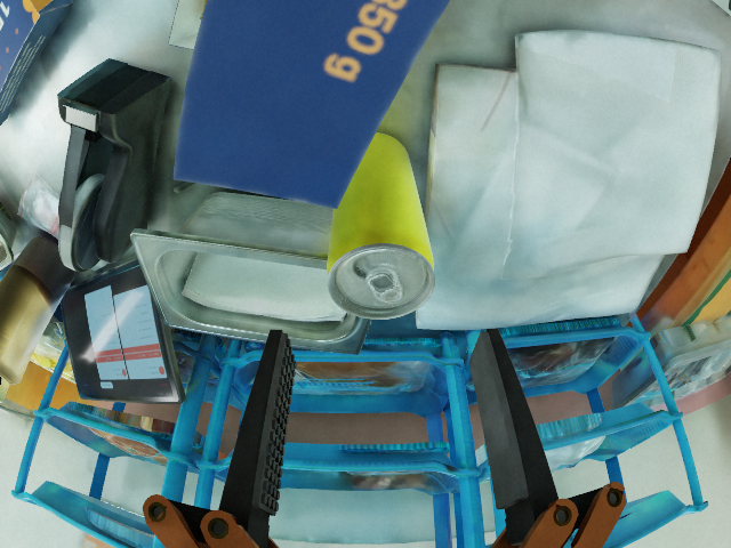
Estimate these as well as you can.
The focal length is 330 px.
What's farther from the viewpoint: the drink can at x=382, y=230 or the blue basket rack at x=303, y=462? The blue basket rack.
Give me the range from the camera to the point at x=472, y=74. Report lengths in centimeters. 18.2 centimeters.
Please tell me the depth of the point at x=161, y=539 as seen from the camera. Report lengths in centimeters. 5.6 centimeters.
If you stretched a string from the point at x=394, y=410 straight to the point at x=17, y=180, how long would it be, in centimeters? 63.0 centimeters.
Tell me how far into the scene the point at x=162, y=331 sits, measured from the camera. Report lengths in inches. 11.7 inches.
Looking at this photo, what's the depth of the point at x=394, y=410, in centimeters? 51.4 centimeters.
